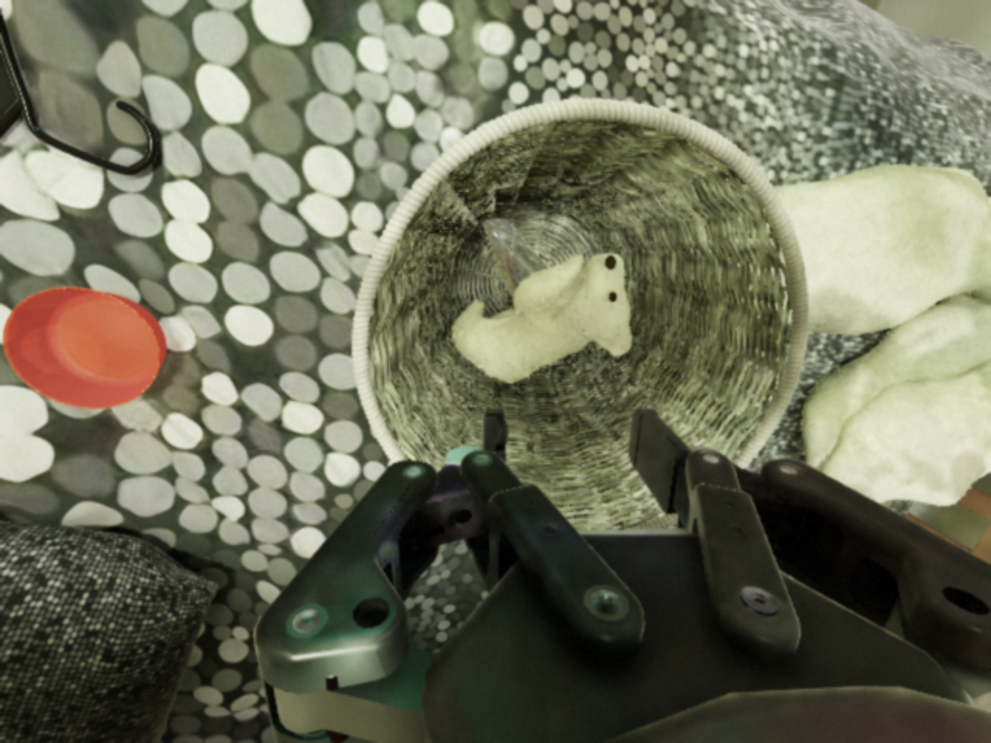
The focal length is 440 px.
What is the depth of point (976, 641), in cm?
7.2
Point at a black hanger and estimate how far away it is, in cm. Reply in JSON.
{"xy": [14, 99], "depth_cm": 36.0}
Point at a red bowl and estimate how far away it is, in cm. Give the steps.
Location: (53, 330)
Endpoints: (68, 405), (97, 291)
Span in pixels = sqrt((97 - 68)**2 + (405 - 291)**2) = 118 px
True span ~ 11.7 cm
Distance = focal length * true span / span in pixels = 440 * 11.7 / 118 = 43.6 cm
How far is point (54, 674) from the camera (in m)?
0.43
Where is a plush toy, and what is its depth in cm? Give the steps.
Location: (581, 311)
Endpoints: (455, 341), (626, 298)
Span in pixels = sqrt((626 - 455)**2 + (341 - 298)**2) = 176 px
True span ~ 16.6 cm
Distance = focal length * true span / span in pixels = 440 * 16.6 / 176 = 41.5 cm
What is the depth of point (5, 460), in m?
0.45
